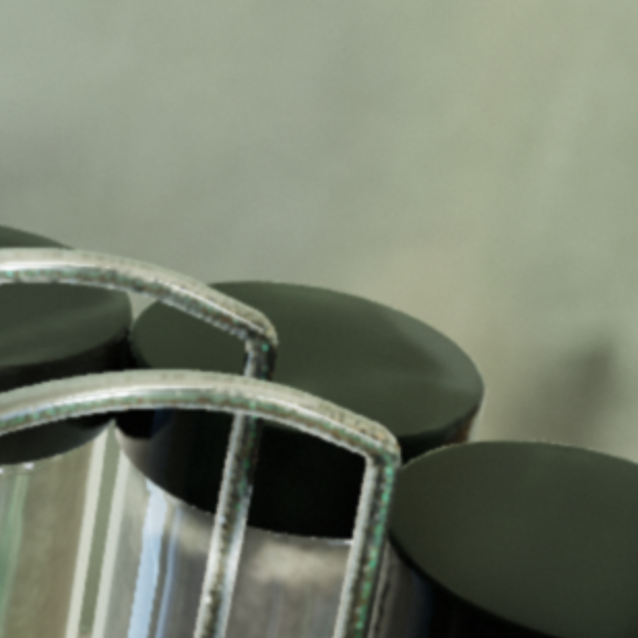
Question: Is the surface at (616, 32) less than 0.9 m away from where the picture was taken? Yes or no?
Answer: yes

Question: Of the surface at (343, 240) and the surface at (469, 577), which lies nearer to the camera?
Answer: the surface at (469, 577)

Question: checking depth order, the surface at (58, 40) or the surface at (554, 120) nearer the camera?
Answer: the surface at (58, 40)

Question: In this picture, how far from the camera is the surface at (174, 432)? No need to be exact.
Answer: 0.24 m

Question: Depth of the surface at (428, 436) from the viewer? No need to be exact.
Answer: 0.24 m

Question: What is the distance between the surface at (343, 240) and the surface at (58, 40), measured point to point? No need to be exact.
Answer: 0.08 m

